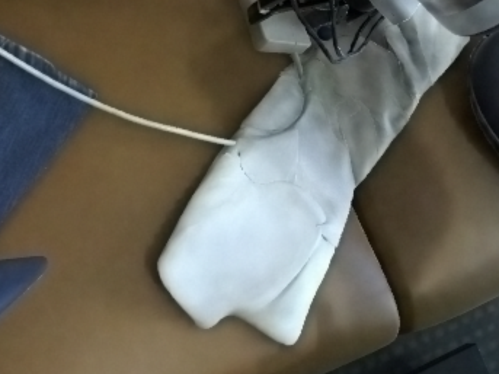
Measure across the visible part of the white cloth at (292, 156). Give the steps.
Physical size ≈ 14.5 cm
Opposite edges: (240, 126), (353, 191)
Size in the image = √((353 − 240)² + (191 − 126)²) = 130 px
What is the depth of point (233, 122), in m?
0.711
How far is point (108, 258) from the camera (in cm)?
62.0
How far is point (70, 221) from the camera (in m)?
0.624
